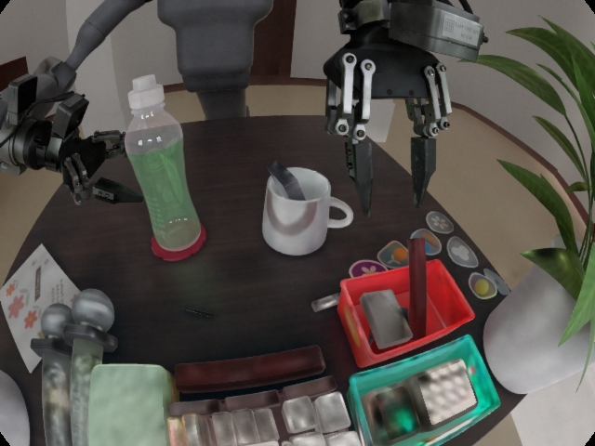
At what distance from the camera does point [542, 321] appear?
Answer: 151 millimeters
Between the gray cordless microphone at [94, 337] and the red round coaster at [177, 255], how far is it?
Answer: 169 millimeters
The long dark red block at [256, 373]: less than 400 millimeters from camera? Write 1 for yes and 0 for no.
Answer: 1
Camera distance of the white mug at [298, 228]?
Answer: 316 millimeters
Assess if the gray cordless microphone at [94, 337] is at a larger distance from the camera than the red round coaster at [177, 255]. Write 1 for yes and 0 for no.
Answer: 0
